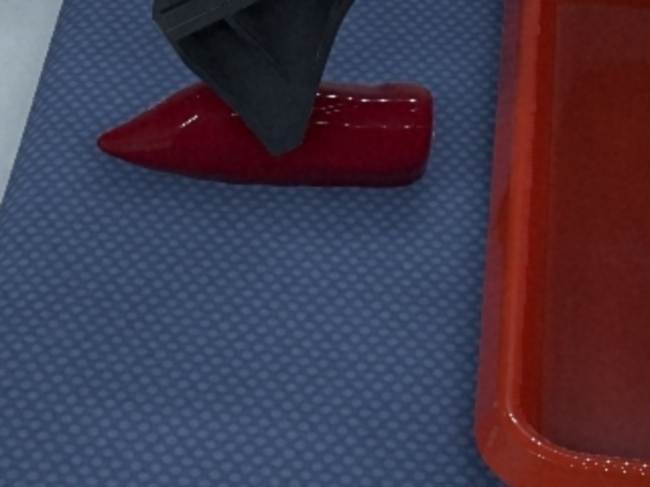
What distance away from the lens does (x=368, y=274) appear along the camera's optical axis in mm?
811

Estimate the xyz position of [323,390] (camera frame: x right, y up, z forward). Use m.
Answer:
(0.000, -0.052, 0.767)

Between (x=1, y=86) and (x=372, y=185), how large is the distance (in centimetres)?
19.1

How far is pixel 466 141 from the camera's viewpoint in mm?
870

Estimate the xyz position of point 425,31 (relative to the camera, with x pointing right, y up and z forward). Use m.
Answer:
(0.042, 0.090, 0.921)

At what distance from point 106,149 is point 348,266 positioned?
0.348 ft

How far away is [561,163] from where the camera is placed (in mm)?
858

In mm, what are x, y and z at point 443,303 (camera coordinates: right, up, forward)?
(44, -22, 802)

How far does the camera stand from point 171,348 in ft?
2.556

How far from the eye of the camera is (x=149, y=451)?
2.436 feet

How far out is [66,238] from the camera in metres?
0.818

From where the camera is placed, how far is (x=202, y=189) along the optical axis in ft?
2.762

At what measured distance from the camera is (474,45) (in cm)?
91.5

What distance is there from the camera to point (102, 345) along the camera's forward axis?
778mm

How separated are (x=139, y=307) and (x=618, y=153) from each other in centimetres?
20.6
